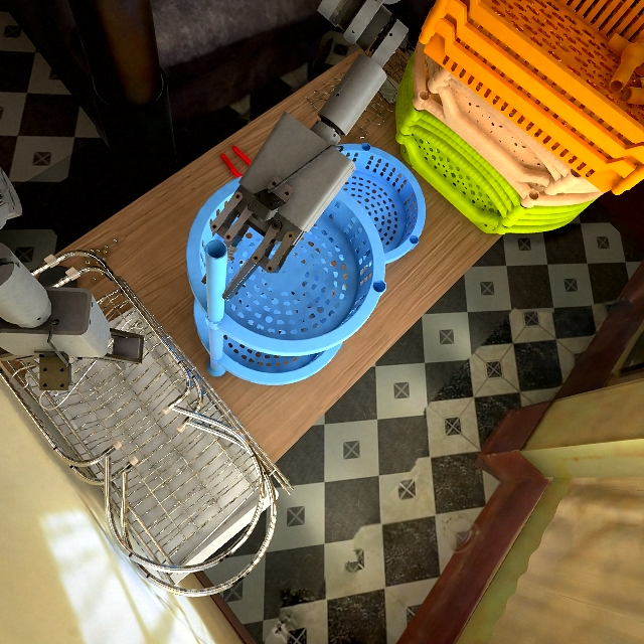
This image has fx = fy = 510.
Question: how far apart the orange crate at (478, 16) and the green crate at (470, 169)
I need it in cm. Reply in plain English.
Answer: The distance is about 33.0 cm.

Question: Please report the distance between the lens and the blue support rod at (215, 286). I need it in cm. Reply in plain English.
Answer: It's about 57.4 cm away.

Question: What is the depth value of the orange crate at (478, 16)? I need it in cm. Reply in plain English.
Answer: Depth: 80.1 cm.

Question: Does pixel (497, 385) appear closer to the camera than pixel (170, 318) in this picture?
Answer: no

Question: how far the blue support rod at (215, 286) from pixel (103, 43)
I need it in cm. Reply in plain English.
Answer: I'd say 60.4 cm.

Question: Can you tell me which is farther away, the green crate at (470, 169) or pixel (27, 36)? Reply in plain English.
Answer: Pixel (27, 36) is further.

